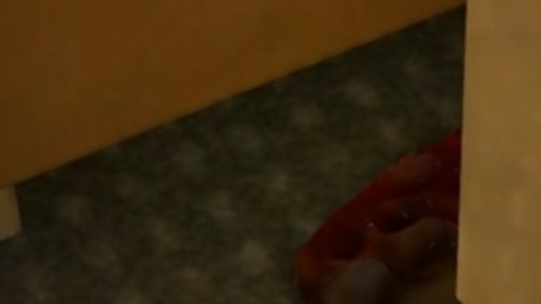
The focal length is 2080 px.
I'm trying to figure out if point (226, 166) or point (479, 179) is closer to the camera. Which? point (479, 179)
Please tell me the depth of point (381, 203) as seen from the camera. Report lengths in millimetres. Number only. 799
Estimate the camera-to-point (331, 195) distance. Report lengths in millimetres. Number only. 808
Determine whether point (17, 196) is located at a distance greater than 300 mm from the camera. Yes
